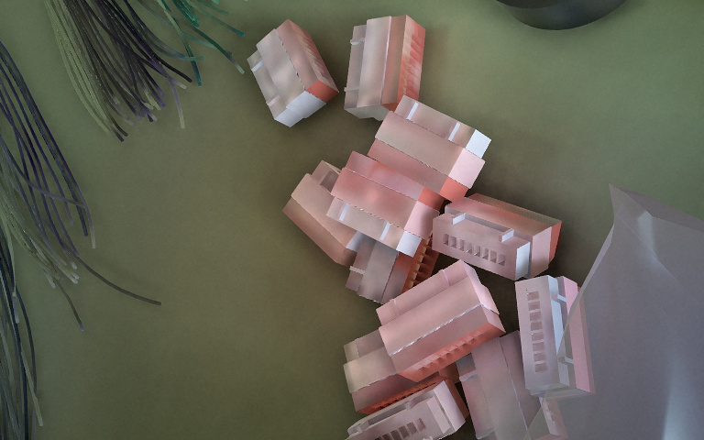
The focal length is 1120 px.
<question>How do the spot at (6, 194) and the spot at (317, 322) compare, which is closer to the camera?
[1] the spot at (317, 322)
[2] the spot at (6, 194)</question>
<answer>1</answer>
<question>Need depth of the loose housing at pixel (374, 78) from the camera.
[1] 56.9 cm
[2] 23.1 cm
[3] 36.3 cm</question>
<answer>3</answer>
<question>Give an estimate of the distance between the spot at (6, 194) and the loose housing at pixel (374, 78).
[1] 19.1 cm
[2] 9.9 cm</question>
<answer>1</answer>
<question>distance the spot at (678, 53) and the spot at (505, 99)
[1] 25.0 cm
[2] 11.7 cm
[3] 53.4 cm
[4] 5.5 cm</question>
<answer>4</answer>
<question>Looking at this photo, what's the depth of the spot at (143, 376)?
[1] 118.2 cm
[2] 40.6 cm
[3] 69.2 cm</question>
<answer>2</answer>
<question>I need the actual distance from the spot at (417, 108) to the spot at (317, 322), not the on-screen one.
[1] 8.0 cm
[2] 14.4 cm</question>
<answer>1</answer>
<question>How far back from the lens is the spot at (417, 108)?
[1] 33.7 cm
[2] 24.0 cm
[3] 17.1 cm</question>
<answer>1</answer>
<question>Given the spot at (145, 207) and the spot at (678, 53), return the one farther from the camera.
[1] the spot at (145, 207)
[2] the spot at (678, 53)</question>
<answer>1</answer>
